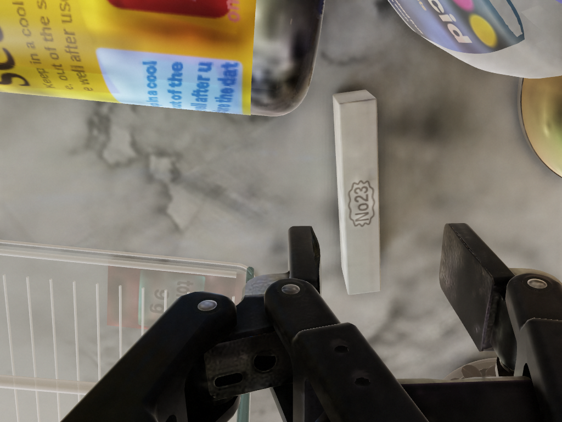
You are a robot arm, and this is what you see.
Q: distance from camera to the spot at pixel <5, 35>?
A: The camera is 12.6 centimeters from the spot at pixel <5, 35>.
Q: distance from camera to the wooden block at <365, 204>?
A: The camera is 19.5 centimeters from the wooden block at <365, 204>.
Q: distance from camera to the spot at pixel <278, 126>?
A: The camera is 21.0 centimeters from the spot at pixel <278, 126>.
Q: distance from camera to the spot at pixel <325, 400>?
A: The camera is 8.6 centimeters from the spot at pixel <325, 400>.
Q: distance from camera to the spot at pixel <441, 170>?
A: The camera is 21.8 centimeters from the spot at pixel <441, 170>.
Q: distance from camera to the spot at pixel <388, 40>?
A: The camera is 19.9 centimeters from the spot at pixel <388, 40>.
